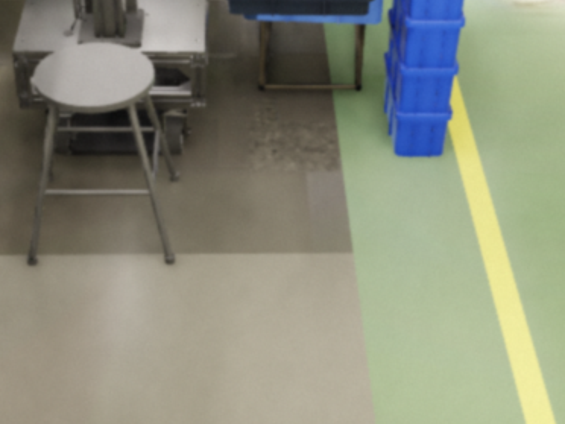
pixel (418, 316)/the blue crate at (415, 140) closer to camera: pixel (418, 316)
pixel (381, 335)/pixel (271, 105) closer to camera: pixel (381, 335)
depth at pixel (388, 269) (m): 3.14
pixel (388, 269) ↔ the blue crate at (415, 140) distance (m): 0.53
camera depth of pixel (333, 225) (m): 3.27
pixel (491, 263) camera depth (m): 3.16
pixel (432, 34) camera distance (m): 3.28
